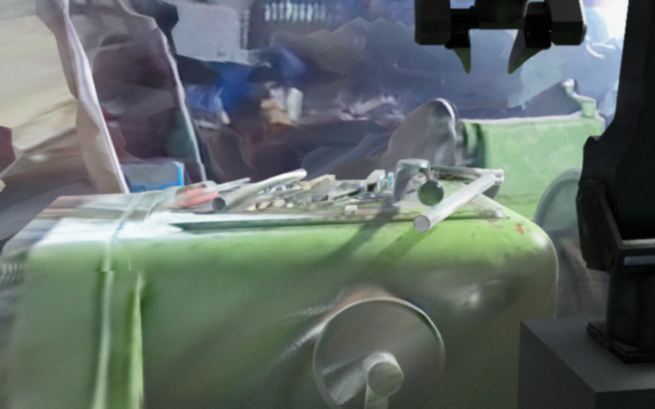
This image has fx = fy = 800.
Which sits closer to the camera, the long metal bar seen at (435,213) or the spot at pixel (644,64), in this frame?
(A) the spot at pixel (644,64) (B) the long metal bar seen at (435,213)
(A)
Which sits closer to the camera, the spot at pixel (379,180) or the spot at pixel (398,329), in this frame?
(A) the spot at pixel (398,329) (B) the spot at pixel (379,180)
(A)
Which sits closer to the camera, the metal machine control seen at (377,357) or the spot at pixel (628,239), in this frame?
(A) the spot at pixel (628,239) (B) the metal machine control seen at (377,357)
(A)
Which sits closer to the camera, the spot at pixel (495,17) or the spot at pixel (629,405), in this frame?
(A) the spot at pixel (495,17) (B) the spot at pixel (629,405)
(B)
